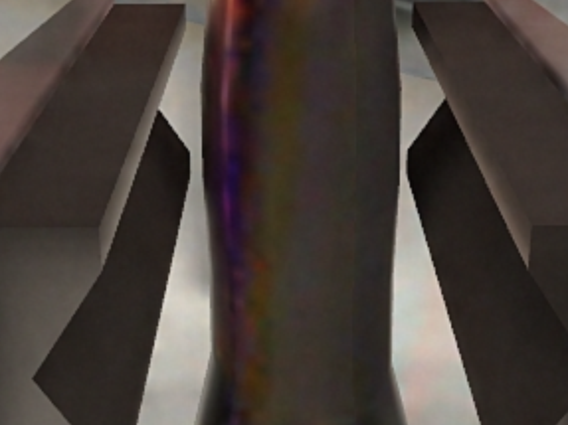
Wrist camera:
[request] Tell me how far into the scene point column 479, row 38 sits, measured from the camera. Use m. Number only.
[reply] 0.104
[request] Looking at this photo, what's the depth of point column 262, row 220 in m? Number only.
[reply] 0.111
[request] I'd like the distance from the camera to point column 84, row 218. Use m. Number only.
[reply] 0.064
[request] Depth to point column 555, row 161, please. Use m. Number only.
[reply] 0.073
